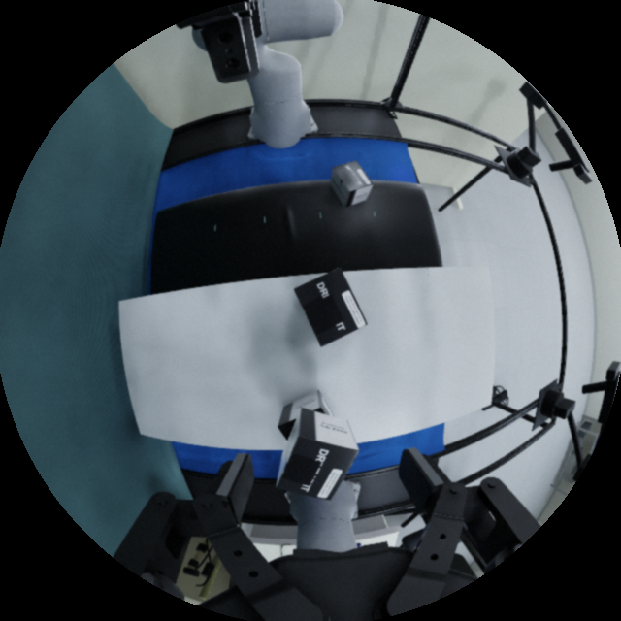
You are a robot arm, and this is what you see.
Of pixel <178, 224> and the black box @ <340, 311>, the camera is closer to the black box @ <340, 311>.
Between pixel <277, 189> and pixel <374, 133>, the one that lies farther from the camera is pixel <374, 133>.
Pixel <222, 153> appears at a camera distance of 17 inches.
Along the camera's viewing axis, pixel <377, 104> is 17 inches out.
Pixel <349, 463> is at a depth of 5 inches.
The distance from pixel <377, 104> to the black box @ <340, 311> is 28 inches.
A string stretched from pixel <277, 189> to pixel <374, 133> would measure 15 inches.
